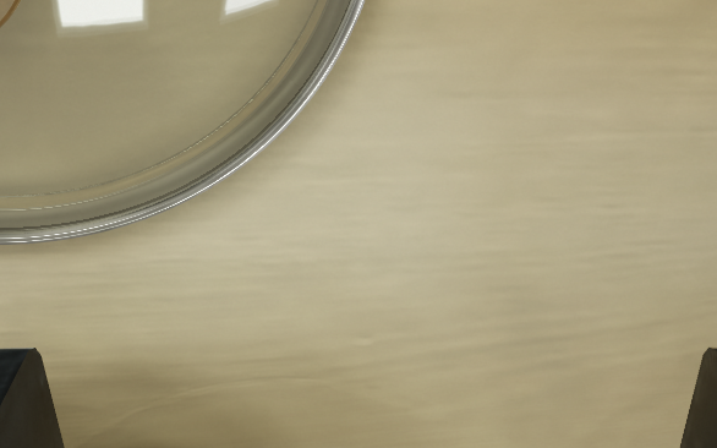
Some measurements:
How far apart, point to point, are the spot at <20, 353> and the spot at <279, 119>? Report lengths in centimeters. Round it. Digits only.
12
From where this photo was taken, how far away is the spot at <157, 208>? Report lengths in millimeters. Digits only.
216
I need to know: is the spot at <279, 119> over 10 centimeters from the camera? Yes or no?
Yes
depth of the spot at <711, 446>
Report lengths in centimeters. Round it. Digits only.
10
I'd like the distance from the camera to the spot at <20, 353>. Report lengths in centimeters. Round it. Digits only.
10
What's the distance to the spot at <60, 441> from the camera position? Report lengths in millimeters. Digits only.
112
